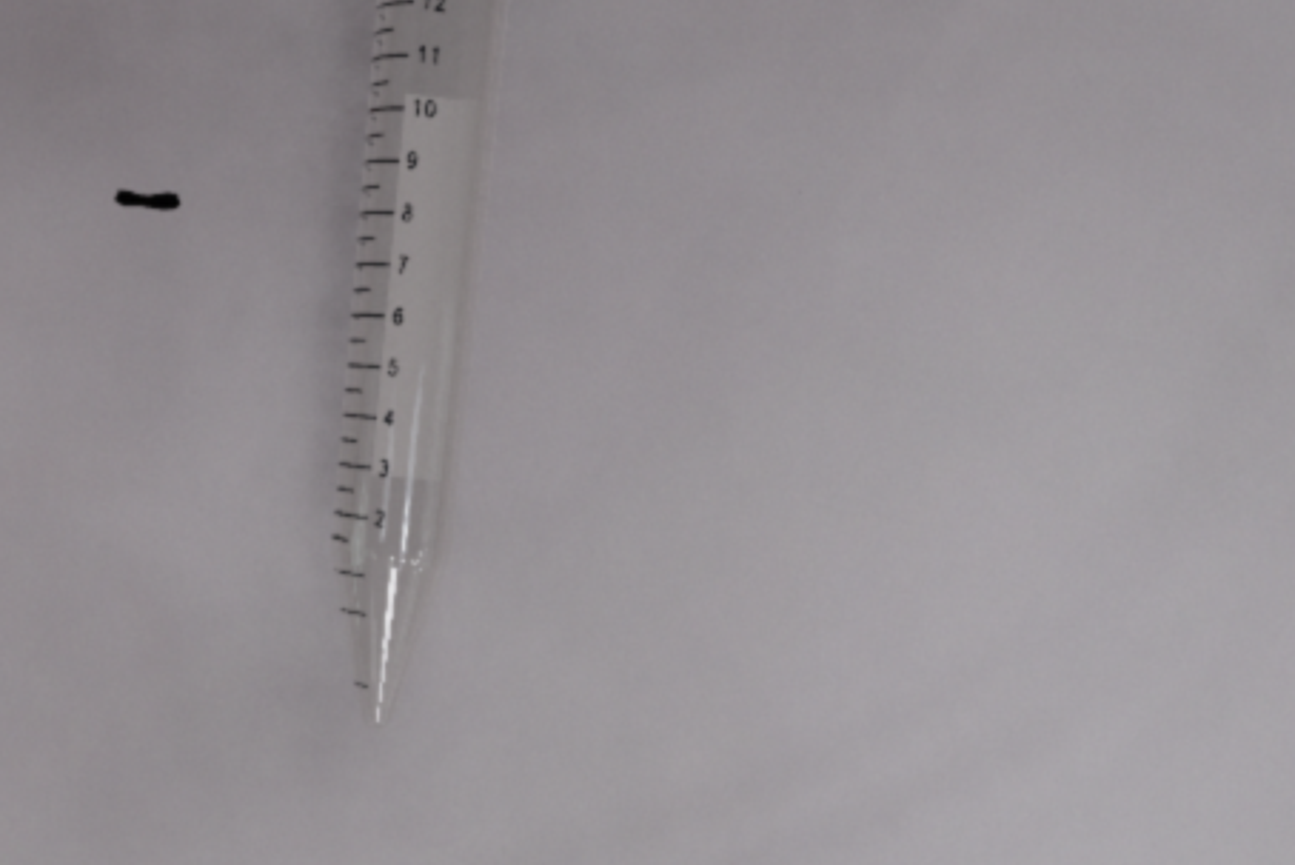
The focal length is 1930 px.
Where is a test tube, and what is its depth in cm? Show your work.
Location: (406, 429)
Edge pixels: (353, 293), (478, 306)
Size in the image = √((478 - 353)² + (306 - 293)²) = 126 px
True size ≈ 1.6 cm
Depth = focal length · true size / size in the image = 1930 · 1.6 / 126 = 24.5 cm
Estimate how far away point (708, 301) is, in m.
0.255
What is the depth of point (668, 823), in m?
0.263
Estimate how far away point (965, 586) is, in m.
0.259
